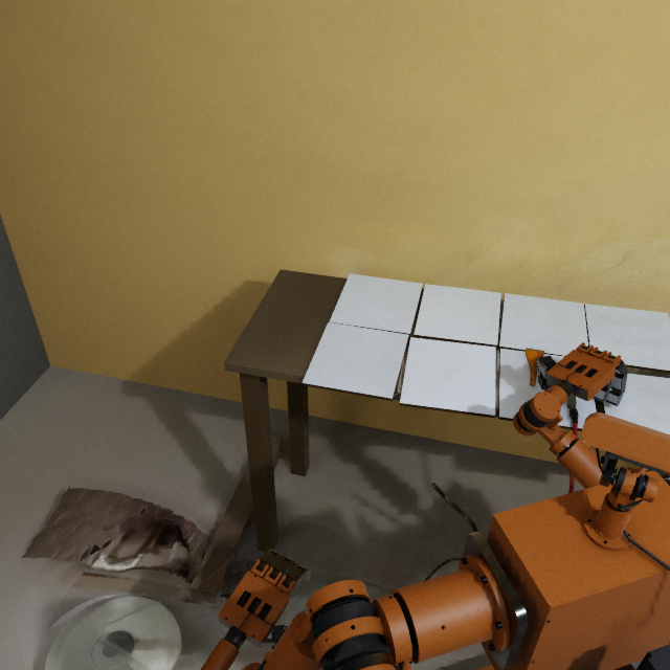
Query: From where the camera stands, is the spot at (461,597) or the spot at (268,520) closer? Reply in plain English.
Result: Going with the spot at (461,597).
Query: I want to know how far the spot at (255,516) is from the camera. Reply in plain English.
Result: Estimated at 241 centimetres.
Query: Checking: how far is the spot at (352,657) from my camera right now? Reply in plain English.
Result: Roughly 90 centimetres.
